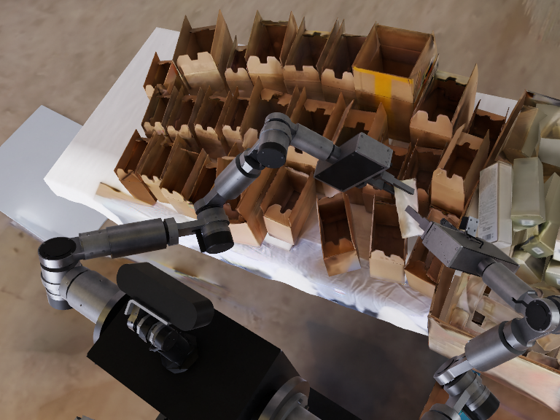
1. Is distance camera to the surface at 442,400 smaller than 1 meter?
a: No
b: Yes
a
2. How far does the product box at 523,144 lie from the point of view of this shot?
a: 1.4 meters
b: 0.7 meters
a
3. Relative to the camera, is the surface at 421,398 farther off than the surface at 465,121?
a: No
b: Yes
b
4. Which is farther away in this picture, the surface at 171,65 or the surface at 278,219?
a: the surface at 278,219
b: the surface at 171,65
b
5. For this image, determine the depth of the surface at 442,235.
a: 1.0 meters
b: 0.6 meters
a
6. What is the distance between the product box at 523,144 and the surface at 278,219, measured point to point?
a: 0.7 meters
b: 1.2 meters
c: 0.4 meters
a
